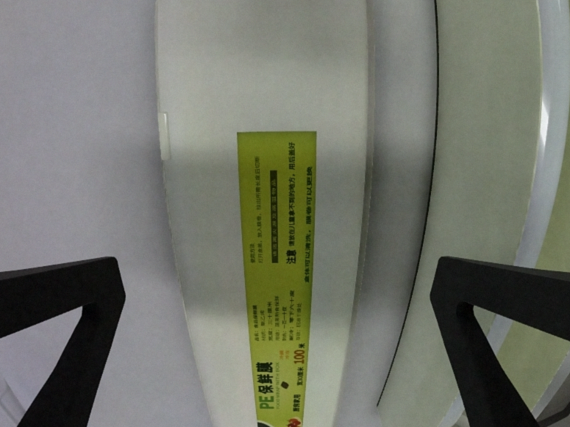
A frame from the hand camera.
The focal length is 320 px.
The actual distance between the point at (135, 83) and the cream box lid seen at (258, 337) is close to 5.2 inches.
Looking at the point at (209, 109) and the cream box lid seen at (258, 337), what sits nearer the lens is the point at (209, 109).
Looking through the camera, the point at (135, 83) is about 4.9 inches away.
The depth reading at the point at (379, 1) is 4.6 inches.
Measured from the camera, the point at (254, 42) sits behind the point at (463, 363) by 1.3 inches.
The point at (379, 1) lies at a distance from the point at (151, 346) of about 9.0 inches.
